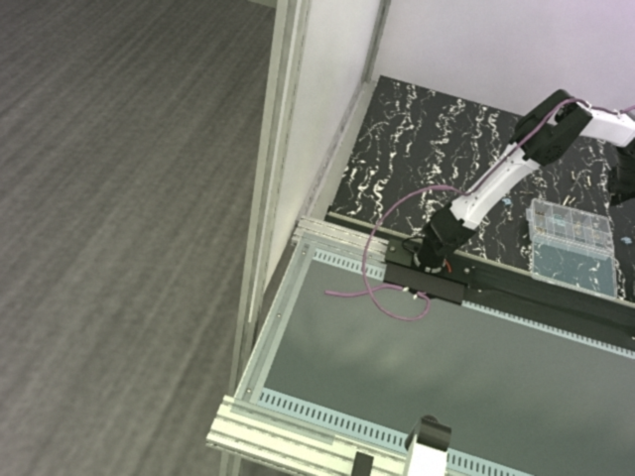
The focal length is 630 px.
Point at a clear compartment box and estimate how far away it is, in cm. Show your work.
Position in the image: (578, 261)
Endpoints: (530, 237), (614, 259)
Size in pixels = √((614 - 530)² + (259 - 237)²) = 87 px
Physical size ≈ 20.9 cm
Depth = focal length · physical size / size in pixels = 630 · 20.9 / 87 = 151.3 cm
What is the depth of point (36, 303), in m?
2.109
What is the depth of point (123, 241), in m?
2.365
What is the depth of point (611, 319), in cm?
143.4
